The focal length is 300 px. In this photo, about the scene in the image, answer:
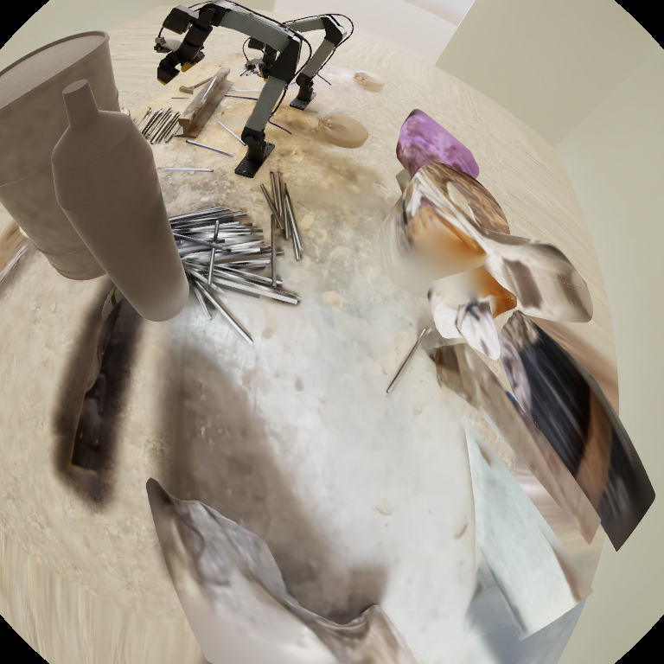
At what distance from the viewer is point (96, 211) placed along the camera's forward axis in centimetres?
27.2

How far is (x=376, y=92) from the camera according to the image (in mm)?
1290

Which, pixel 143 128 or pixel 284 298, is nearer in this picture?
pixel 284 298

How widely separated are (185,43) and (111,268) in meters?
0.621

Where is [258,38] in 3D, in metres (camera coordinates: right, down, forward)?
(-0.179, -0.712, 0.463)

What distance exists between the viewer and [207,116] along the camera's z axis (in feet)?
2.950

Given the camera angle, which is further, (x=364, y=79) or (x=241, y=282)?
(x=364, y=79)

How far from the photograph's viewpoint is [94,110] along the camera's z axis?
0.196m

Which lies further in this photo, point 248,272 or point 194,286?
point 248,272

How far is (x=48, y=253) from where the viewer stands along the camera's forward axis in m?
0.473

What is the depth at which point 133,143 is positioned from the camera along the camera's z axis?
26.0 centimetres

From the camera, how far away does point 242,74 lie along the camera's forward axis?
41.69 inches

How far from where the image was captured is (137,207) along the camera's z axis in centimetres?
32.2

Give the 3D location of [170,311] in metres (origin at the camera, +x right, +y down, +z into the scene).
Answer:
(-0.374, -0.047, 0.627)

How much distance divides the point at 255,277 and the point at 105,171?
51.2 centimetres

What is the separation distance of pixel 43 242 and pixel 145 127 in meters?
0.697

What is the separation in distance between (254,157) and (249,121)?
0.146 m
